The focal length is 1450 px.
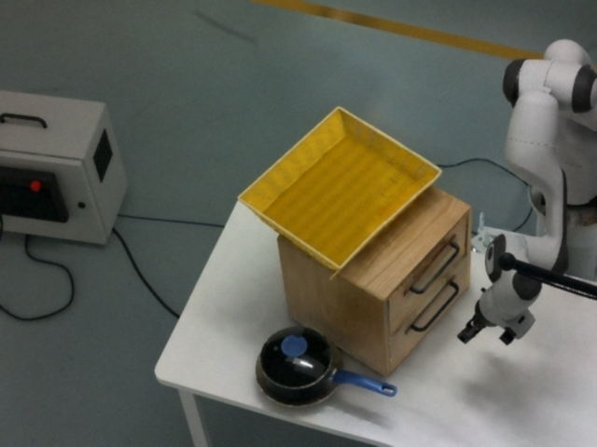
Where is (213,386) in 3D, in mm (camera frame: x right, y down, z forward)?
(-209, 399, 3565)

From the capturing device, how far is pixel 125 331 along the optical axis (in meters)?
4.582

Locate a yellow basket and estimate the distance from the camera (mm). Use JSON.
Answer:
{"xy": [402, 188], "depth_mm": 3447}

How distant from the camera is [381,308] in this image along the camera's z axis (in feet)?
10.832

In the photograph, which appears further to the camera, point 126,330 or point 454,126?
point 454,126

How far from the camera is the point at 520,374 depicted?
138.29 inches

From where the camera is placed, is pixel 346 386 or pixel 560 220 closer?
pixel 560 220

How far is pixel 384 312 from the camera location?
331.5 centimetres

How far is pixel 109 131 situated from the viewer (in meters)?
4.640

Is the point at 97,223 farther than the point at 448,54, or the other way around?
the point at 448,54

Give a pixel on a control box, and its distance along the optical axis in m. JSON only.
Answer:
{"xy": [40, 164], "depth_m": 4.466}

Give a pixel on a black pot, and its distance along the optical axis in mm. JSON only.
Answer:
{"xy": [354, 379], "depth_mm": 3425}

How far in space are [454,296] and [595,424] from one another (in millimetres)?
447

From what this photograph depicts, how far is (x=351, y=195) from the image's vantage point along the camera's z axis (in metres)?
3.448

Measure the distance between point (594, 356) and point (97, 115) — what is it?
1.810 m

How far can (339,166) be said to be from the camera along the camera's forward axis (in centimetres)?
350.4

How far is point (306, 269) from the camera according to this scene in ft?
11.217

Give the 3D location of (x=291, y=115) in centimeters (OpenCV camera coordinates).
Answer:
(-2.4, -37.5, 506.0)

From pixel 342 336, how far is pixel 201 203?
1434 millimetres

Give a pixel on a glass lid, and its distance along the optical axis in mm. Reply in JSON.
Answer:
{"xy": [279, 354], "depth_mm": 3475}

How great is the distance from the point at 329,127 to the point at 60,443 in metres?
1.454
